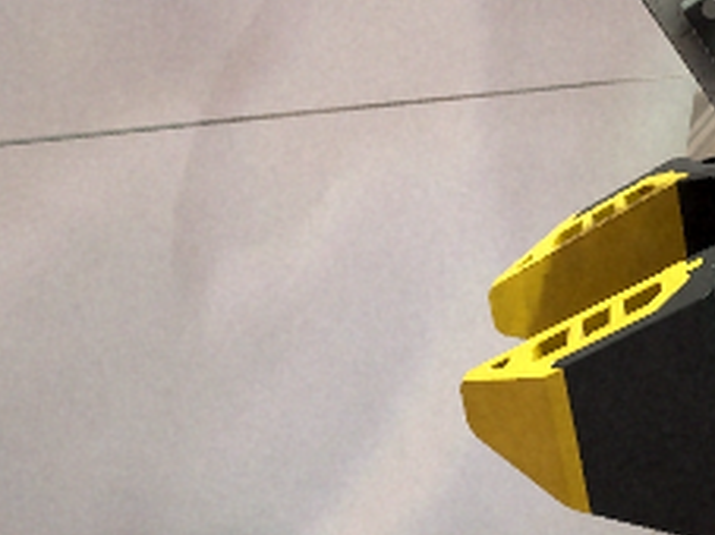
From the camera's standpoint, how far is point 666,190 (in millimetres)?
302

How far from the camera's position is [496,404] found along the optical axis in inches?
10.14

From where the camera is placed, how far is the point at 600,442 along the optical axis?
0.239m

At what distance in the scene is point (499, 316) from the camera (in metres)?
0.324

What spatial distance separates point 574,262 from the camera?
0.314 m

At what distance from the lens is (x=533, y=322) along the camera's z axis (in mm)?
323

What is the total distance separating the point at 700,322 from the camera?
22.3cm

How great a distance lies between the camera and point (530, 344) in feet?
0.850

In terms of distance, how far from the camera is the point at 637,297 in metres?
0.247
